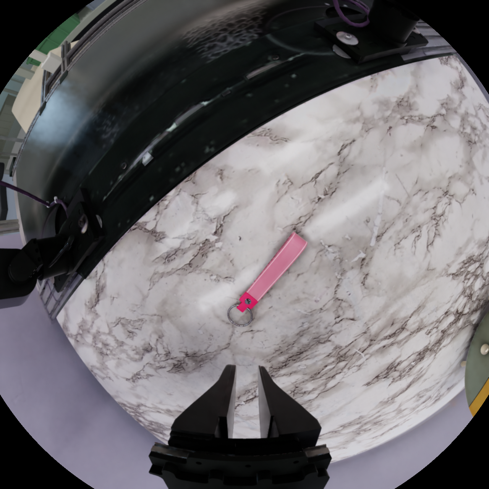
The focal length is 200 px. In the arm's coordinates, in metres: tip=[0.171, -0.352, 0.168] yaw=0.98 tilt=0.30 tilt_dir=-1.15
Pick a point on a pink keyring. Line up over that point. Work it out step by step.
Pink keyring: pixel (280, 264)
Going straight down, the gripper lands at: (257, 329)
Gap right in the picture: about 0.023 m
Gap up in the picture: about 0.085 m
Picture right, in the arm's axes = (cos(yaw), sin(yaw)) = (cos(0.98), sin(0.98)) = (0.557, 0.830)
Picture up, in the arm's axes = (-sin(yaw), cos(yaw)) = (-0.830, 0.557)
Move = gap right * picture right + gap up * picture up = 0.023 * (0.557, 0.830) + 0.085 * (-0.830, 0.557) = (-0.058, 0.066) m
New position = tip + move = (0.171, -0.352) + (-0.058, 0.066) = (0.113, -0.286) m
Distance to move = sqrt((-0.058)^2 + 0.066^2) = 0.088 m
Lined up to begin with (within 0.02 m)? 0.088 >= 0.02, so no
